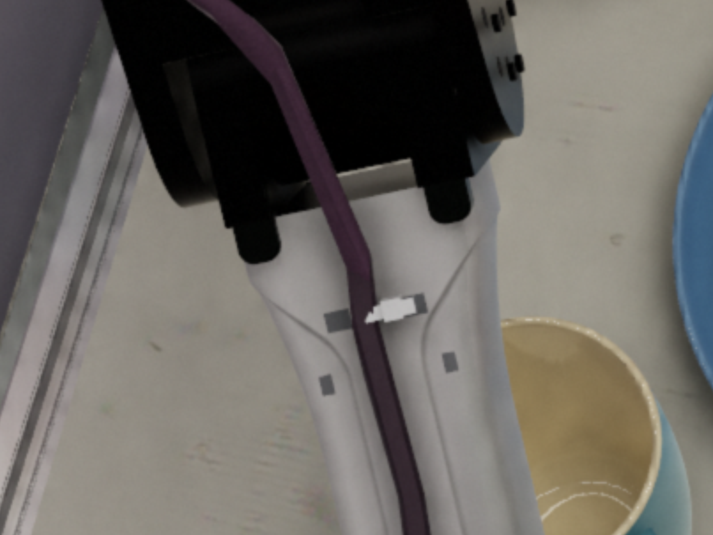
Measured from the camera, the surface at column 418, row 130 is 1.20 metres away.
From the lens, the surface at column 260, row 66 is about 1.17 metres away.
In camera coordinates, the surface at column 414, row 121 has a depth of 1.20 metres.
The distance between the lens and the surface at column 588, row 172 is 1.49 metres.
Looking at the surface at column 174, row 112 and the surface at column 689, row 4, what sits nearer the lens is the surface at column 174, row 112.
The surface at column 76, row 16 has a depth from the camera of 1.59 metres.
